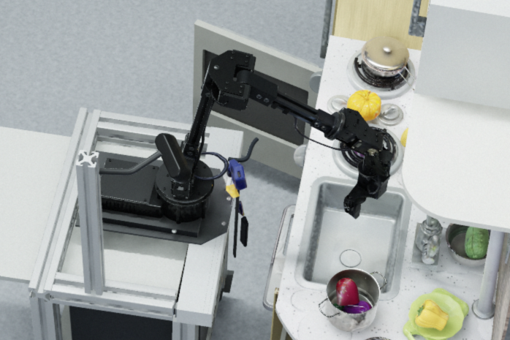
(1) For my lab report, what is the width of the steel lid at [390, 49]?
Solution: ~9 centimetres
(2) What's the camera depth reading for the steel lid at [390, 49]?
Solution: ~324 centimetres
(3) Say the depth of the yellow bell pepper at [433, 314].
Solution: ~289 centimetres
